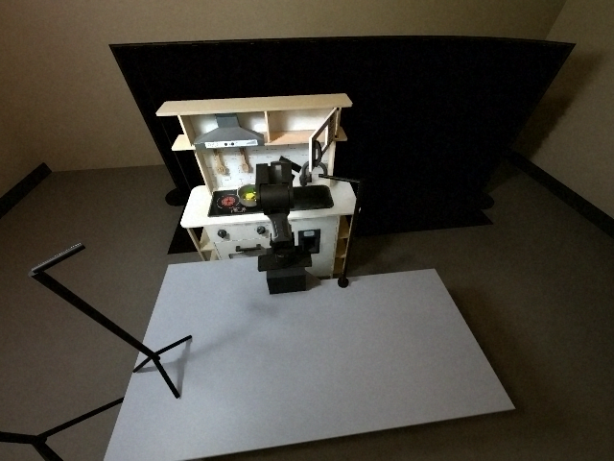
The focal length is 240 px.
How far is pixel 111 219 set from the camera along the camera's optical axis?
188.1 centimetres

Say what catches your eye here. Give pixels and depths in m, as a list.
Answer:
- microwave door (321,144): 0.907 m

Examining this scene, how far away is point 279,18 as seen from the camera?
1.75m

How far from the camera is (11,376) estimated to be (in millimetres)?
1139

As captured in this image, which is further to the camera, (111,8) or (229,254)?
(111,8)

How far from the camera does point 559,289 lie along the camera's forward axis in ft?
4.73

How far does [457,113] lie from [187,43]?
5.866 ft

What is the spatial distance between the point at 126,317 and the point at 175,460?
97.8 cm

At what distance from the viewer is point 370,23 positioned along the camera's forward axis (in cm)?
183.1

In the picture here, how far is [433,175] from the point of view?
2.07 m

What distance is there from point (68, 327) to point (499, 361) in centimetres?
220.2

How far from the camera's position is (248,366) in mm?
769

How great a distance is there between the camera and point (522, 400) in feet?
3.49

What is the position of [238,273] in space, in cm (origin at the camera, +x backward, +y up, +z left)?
(-100.9, -17.7, 28.4)

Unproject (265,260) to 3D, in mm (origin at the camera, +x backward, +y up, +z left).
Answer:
(-909, -113, 156)

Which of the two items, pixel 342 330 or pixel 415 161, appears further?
pixel 415 161

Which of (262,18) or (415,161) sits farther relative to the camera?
(415,161)

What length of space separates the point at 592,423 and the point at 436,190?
5.191 ft
